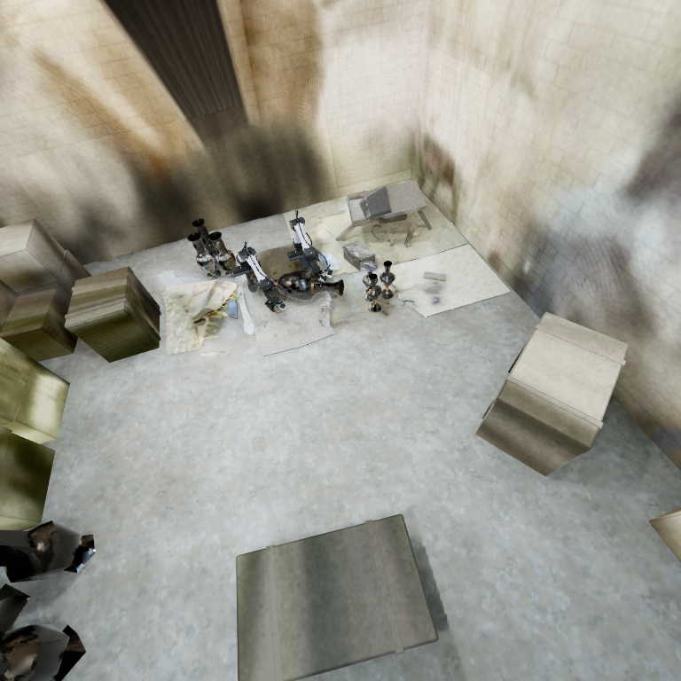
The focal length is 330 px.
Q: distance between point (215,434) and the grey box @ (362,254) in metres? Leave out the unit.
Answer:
1.70
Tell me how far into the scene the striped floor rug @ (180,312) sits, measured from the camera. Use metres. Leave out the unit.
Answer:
2.62
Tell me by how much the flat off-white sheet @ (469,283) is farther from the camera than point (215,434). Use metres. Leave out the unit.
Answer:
0.52
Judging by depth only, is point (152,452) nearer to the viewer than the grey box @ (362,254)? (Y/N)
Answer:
Y
